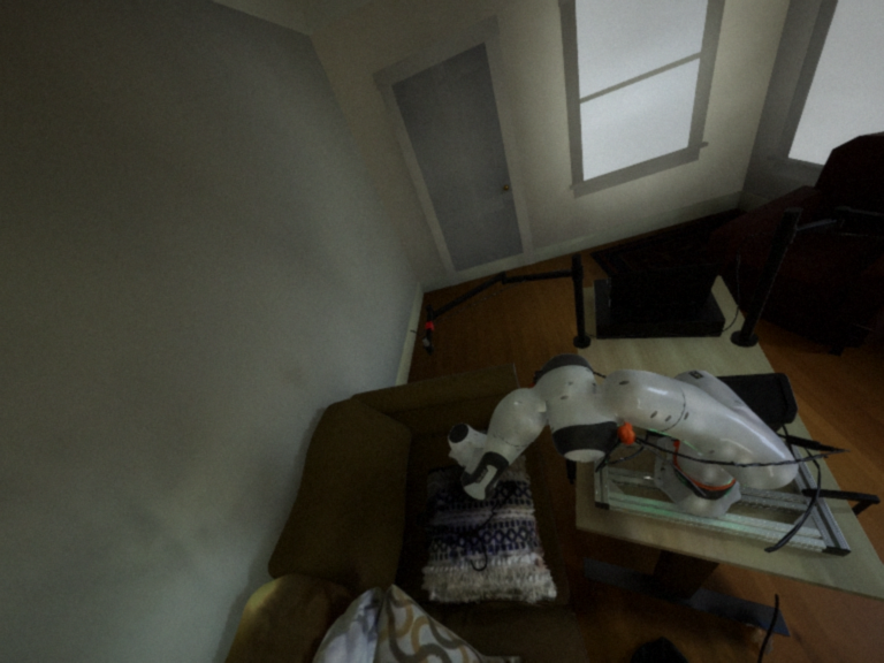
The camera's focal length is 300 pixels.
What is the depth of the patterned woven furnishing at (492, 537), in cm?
106.9
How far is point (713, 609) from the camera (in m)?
1.079
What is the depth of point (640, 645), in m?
1.138
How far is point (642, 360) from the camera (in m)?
1.221
